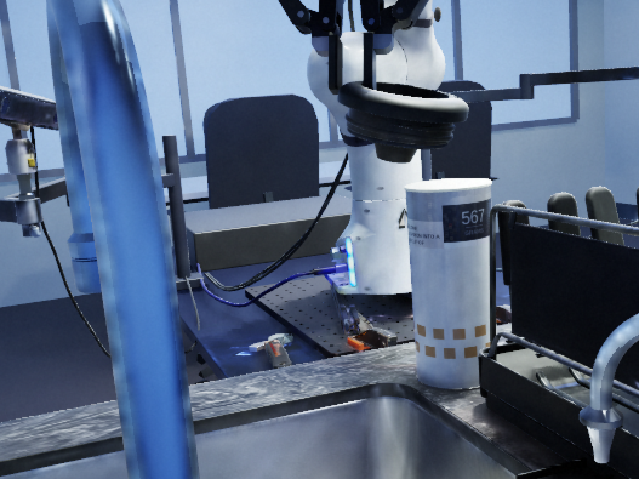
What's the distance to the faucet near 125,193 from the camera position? Roughly 0.172 m
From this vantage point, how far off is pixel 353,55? Roughly 1.084 m
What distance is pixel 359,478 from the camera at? Roughly 0.720 m
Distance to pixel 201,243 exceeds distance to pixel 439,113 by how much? Roughly 1.208 m
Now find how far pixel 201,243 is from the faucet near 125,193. Roughly 1.551 m
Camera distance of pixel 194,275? Roughly 1.568 m
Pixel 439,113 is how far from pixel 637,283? Roughly 0.158 m
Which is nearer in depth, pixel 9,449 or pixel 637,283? Pixel 637,283
